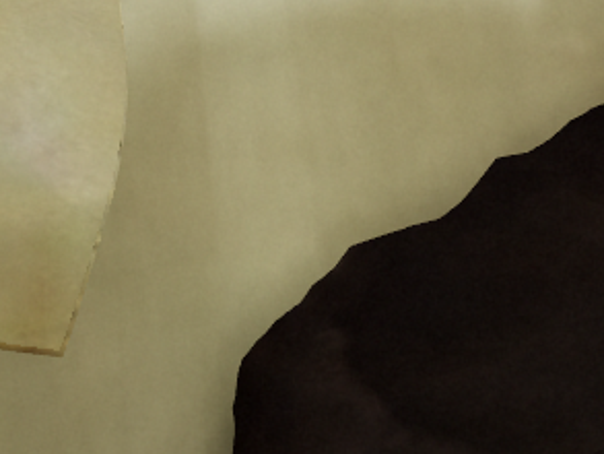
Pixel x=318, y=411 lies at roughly 34 cm from the camera.
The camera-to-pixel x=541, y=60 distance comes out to 43 cm.
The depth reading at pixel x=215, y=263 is 40 cm.
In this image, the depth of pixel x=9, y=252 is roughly 24 cm.
